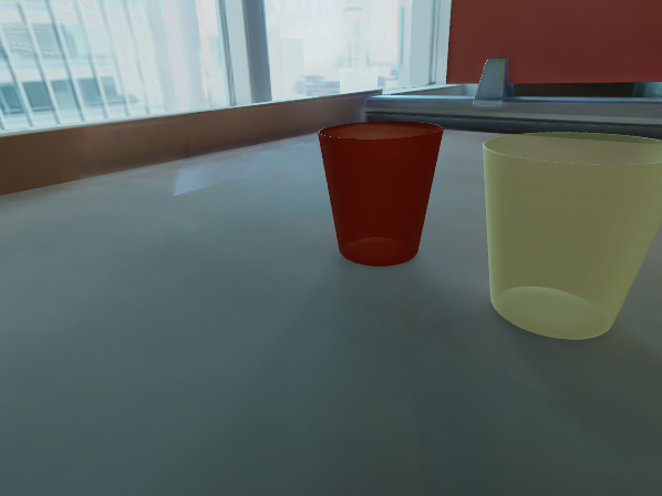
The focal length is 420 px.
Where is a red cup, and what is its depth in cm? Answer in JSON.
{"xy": [374, 157], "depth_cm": 22.9}
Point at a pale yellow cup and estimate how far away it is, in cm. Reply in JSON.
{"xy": [598, 209], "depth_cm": 15.6}
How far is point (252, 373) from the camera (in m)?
0.18
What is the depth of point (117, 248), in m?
0.32
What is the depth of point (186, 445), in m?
0.15
